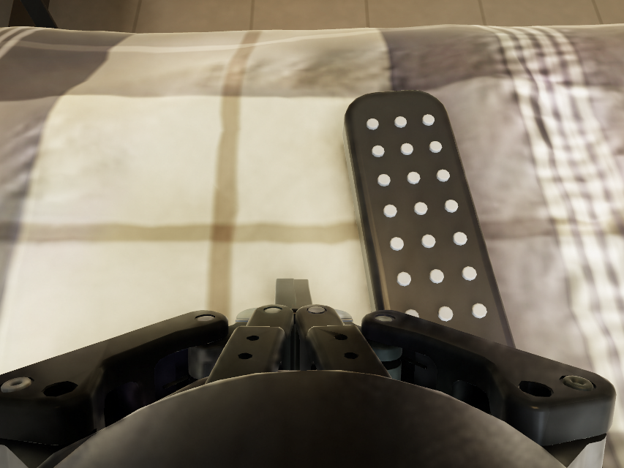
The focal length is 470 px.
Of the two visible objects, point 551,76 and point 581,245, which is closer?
point 581,245

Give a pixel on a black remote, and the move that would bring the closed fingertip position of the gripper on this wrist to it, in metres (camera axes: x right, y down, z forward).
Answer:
[388, 186], offset (0.038, -0.046, 0.010)

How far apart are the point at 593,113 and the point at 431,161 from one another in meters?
0.101

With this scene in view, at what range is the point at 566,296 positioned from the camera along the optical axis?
0.627ft

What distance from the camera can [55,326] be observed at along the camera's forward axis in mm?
172

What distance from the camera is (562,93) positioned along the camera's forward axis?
0.775 feet

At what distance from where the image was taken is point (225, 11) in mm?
1299

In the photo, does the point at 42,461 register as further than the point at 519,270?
No

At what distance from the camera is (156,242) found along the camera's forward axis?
193 mm

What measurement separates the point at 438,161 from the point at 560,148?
2.72 inches

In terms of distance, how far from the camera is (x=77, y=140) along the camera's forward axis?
207 mm

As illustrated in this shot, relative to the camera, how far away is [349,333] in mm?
106

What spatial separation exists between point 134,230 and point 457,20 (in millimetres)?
1343

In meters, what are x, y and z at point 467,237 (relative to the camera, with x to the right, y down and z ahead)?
(0.058, 0.001, 0.181)

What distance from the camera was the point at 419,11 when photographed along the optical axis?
51.99 inches

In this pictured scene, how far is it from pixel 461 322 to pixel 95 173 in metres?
0.163

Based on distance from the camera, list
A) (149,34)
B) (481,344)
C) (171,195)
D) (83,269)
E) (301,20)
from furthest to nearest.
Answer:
(301,20) > (149,34) > (171,195) > (83,269) > (481,344)

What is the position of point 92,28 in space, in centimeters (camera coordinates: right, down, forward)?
(-59.8, -56.1, 125.7)
